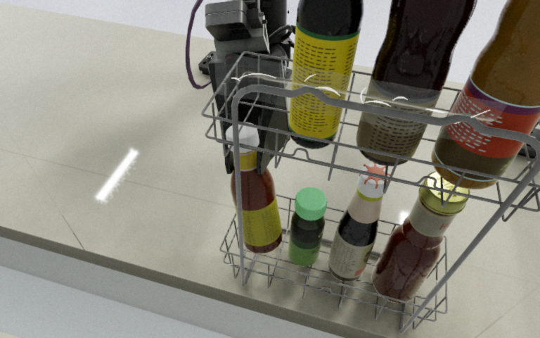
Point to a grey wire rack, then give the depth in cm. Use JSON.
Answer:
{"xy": [529, 176], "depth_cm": 24.7}

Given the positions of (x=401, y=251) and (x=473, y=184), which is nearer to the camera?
(x=473, y=184)

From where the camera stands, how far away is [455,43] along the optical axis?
0.250 m

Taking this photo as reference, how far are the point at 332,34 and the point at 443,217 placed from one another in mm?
209

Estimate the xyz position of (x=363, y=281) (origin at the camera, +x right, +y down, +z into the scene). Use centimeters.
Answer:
(12.3, 14.8, 50.3)

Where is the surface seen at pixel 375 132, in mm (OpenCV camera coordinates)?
(84, -29, 304)

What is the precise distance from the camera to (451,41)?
0.244 m

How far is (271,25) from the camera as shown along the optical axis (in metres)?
0.465

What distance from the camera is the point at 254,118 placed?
457 millimetres

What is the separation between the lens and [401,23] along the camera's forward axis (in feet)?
0.801

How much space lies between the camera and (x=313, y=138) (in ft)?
0.923

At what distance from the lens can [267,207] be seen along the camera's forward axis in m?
0.430

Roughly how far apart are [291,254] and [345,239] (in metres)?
0.096

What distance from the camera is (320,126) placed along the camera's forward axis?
0.314m

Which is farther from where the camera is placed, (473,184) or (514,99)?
(473,184)

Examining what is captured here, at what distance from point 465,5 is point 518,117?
0.279 ft

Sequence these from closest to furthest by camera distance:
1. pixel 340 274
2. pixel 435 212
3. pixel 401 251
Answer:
pixel 435 212 < pixel 401 251 < pixel 340 274

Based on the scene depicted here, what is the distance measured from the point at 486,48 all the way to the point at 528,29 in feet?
0.112
